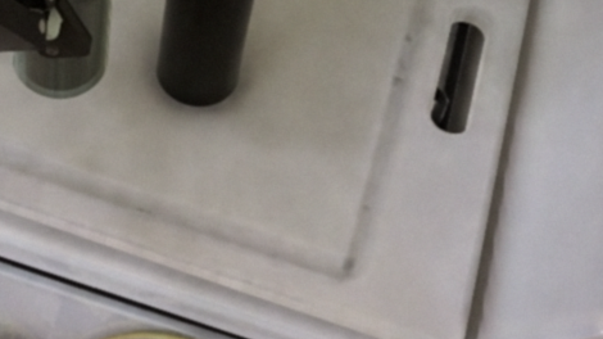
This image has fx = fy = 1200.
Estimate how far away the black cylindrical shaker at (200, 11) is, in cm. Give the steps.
Physical size ≈ 3.9 cm
Opposite edges: (164, 4), (249, 21)
Size in pixels = √((249 - 164)² + (21 - 4)²) = 87 px
Depth = focal length · physical size / size in pixels = 1200 · 3.9 / 87 = 53.8 cm
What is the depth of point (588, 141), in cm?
52.3
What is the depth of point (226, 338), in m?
0.585
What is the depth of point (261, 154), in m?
0.559
